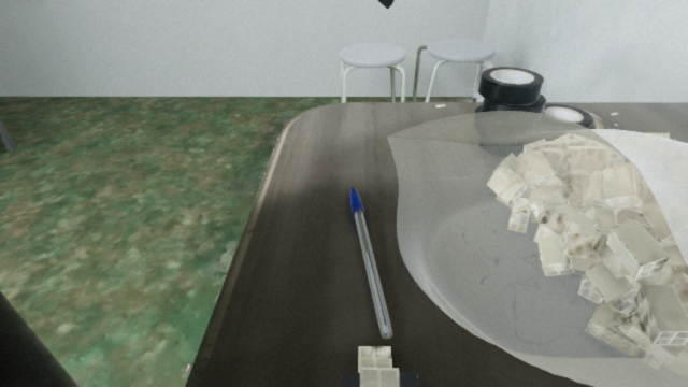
1. How far forward along the gripper's pointing direction does the blue capped clear pen near [373, 283] sit relative to the gripper's fingertips? Answer in a sentence.
That'd be 0.101m.
